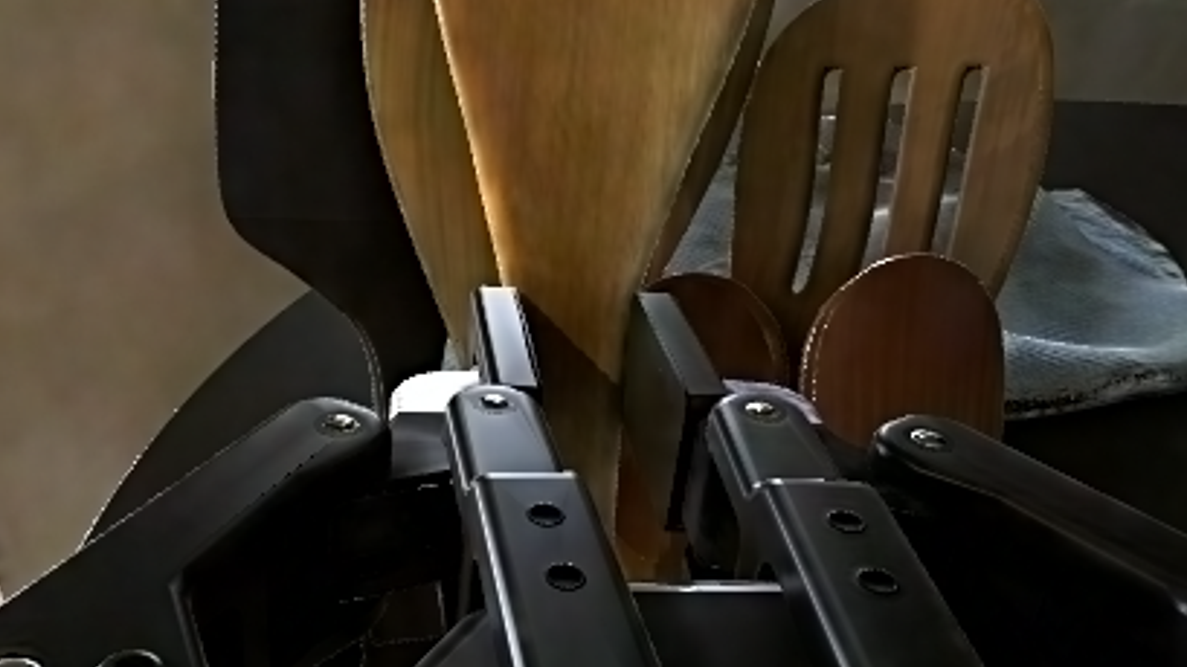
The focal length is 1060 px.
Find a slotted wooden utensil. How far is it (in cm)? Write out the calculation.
Pixel: (886, 15)
Endpoints: (737, 162), (1038, 186)
Apparent span = √((1038 - 737)² + (186 - 162)²) = 302 px
Physical span ≈ 5.8 cm
Depth = focal length × physical span / apparent span = 1060 × 5.8 / 302 = 20.4 cm
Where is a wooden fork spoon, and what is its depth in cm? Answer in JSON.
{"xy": [578, 123], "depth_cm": 16.5}
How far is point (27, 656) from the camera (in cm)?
8.4
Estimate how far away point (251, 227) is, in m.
0.217
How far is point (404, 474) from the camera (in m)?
0.121
